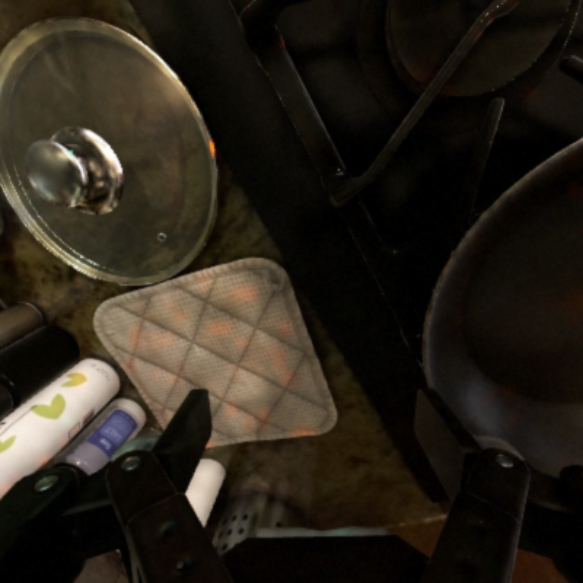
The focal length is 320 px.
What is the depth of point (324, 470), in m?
0.359
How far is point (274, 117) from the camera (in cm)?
22.2
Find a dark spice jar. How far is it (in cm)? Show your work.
Pixel: (35, 351)
Endpoints: (13, 344), (45, 386)
Size in pixels = sqrt((45 - 13)^2 + (386 - 344)^2) = 53 px
Physical size: about 4.9 cm
Distance from the camera = focal length * physical size / size in pixels = 320 * 4.9 / 53 = 29.6 cm
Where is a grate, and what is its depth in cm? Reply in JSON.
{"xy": [432, 248], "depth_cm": 21.6}
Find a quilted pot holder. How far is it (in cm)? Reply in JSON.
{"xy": [274, 382], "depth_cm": 30.9}
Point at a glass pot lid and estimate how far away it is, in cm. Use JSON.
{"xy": [86, 95], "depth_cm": 21.5}
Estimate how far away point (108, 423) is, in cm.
32.7
